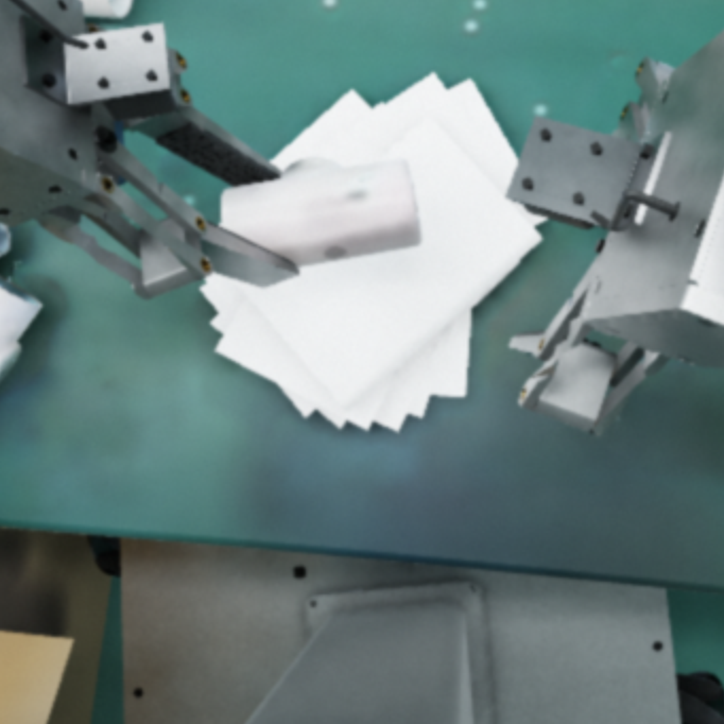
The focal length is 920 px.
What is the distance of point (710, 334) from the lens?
0.679 feet

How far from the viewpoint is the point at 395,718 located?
22.70 inches

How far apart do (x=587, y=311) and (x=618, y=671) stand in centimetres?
76.7

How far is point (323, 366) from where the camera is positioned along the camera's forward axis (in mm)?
536

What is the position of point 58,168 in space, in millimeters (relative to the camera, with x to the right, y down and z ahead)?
(-97, -64, 310)

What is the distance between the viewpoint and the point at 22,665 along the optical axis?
652mm

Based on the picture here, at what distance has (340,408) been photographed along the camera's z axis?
54.1 centimetres

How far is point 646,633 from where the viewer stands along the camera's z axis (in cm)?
93.2

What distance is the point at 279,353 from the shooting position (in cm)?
54.8

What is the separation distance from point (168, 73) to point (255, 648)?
76.3cm

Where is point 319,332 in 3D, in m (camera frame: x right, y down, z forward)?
(-0.023, -0.019, 0.538)

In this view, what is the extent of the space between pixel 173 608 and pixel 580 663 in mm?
415

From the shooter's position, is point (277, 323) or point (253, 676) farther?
point (253, 676)

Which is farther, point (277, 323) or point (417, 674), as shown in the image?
point (417, 674)

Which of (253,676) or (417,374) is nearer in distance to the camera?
(417,374)

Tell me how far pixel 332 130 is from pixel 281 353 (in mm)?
139

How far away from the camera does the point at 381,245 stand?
1.479ft
